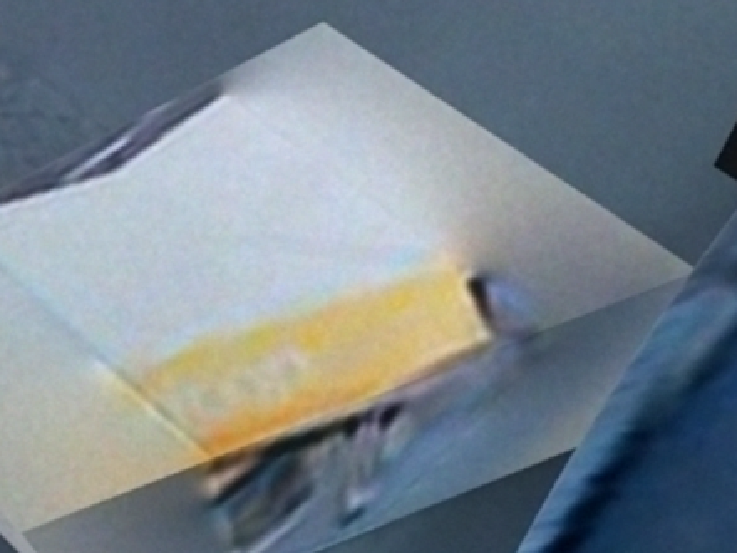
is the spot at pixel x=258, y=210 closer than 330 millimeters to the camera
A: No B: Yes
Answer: A
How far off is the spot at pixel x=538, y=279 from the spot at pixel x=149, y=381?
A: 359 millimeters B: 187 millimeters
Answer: B
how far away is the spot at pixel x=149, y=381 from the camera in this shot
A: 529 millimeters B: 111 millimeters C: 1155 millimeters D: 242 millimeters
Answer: A
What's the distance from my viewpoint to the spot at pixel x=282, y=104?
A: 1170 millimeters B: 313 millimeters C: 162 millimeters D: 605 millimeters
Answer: D
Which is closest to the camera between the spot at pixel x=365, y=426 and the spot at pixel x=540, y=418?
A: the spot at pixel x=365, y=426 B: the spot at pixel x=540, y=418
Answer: A
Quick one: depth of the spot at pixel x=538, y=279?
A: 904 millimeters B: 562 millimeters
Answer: B
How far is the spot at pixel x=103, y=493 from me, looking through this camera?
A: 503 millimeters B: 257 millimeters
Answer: A
